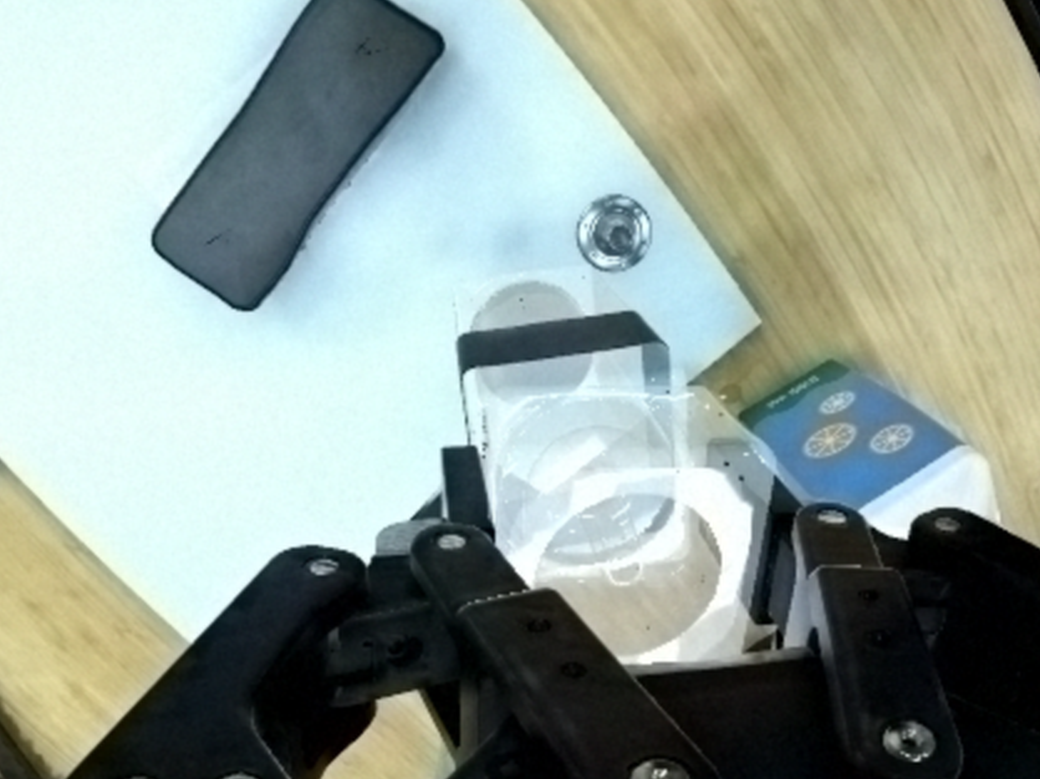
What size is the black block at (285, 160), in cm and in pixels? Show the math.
Real size ≈ 12.4 cm
Opposite edges: (200, 286), (394, 2)
Size in the image = √((394 - 200)² + (286 - 2)²) = 344 px
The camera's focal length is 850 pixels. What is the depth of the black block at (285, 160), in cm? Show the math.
Distance = focal length × real size / size in the image = 850 × 12.4 / 344 = 30.6 cm
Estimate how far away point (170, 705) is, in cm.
8.4
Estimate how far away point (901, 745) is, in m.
0.065
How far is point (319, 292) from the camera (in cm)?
33.9
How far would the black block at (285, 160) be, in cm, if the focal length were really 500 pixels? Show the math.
Distance = focal length × real size / size in the image = 500 × 12.4 / 344 = 18.0 cm
